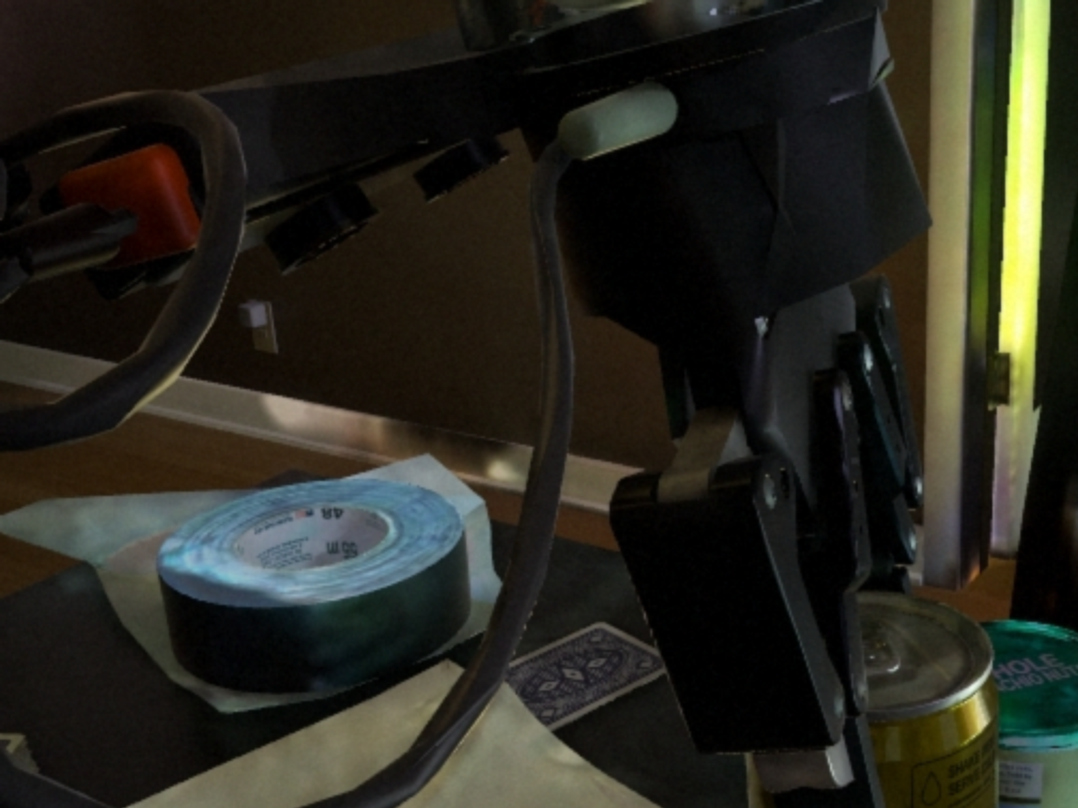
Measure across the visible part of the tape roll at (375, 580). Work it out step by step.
Actual span: about 14.8 cm
Edge pixels: (164, 611), (467, 560)
Apparent span = sqrt((467 - 164)^2 + (611 - 560)^2) = 307 px
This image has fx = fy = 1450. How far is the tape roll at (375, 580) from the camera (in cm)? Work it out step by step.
Distance = focal length * actual span / apparent span = 1450 * 14.8 / 307 = 69.9 cm
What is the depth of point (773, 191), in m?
0.26
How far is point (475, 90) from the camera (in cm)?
27.2
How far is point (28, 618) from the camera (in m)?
0.78
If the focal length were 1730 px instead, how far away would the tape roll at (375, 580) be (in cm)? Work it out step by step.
Distance = focal length * actual span / apparent span = 1730 * 14.8 / 307 = 83.4 cm
